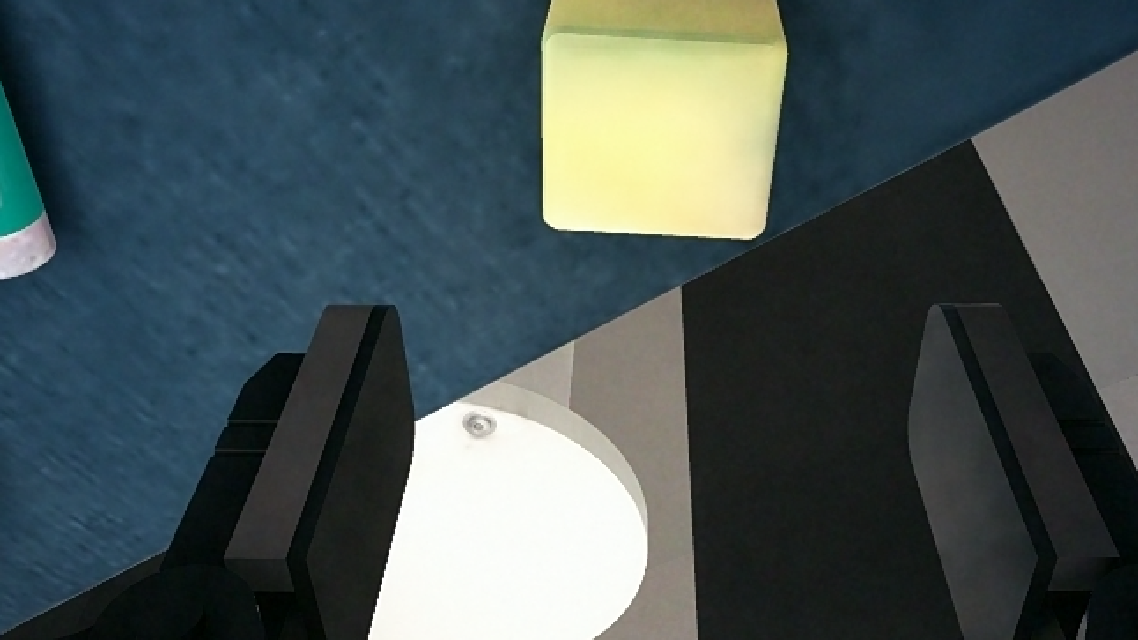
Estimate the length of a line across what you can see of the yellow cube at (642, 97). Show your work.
True size ≈ 3.5 cm
Endpoints: (542, 92), (780, 104)
Apparent size = √((780 - 542)² + (104 - 92)²) = 238 px
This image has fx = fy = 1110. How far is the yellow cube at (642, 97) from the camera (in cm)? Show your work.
Distance from the camera = focal length × true size / apparent size = 1110 × 3.5 / 238 = 16.3 cm
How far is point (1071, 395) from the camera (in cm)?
11.1
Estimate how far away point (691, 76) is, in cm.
16.3
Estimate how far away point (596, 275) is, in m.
0.228
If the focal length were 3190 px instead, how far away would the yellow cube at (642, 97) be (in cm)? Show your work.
Distance from the camera = focal length × true size / apparent size = 3190 × 3.5 / 238 = 46.9 cm
